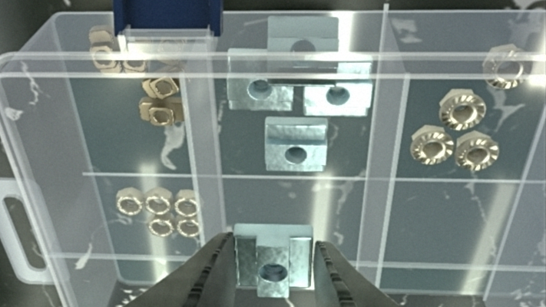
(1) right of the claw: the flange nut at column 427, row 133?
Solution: Yes.
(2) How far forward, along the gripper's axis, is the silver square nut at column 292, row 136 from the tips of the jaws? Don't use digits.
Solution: Two inches.
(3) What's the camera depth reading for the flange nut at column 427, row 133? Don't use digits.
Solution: Seven inches.
